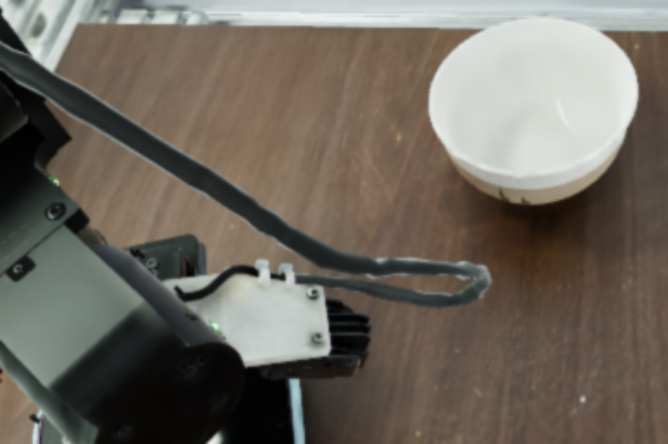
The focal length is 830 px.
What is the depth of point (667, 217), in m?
0.495
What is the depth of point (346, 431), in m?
0.458
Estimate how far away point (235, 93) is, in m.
0.587
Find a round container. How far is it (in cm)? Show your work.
Location: (513, 109)
Endpoints: (447, 152), (629, 61)
Apparent size = sqrt((629 - 447)^2 + (152 - 61)^2) = 203 px
Actual size ≈ 11.7 cm
Distance from the camera = focal length * actual size / apparent size = 830 * 11.7 / 203 = 47.8 cm
